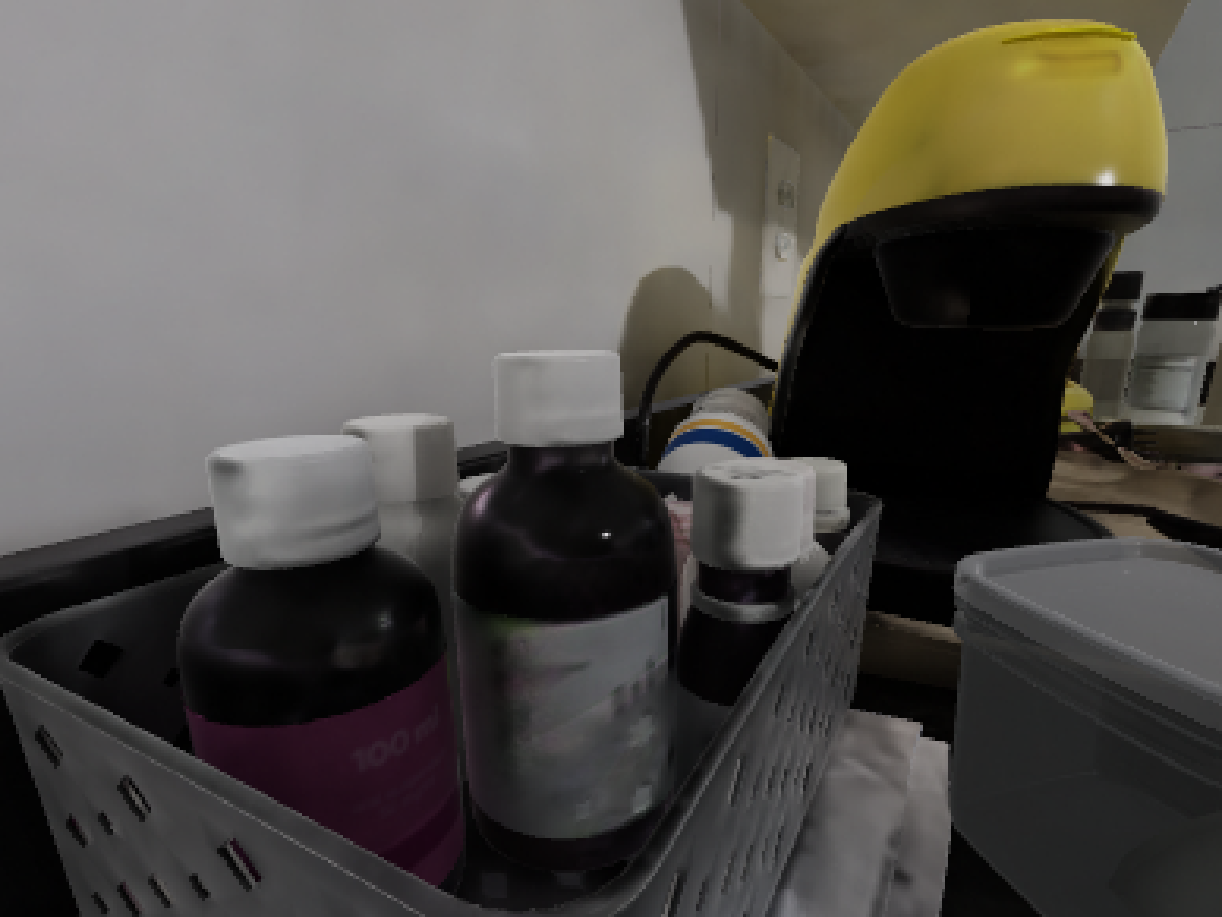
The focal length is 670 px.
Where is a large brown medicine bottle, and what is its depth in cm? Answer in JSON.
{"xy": [543, 786], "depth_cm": 14.8}
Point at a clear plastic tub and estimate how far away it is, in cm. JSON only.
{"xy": [1122, 795], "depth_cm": 13.1}
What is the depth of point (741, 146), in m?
0.486
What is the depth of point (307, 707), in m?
0.116
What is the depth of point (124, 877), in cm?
11.5
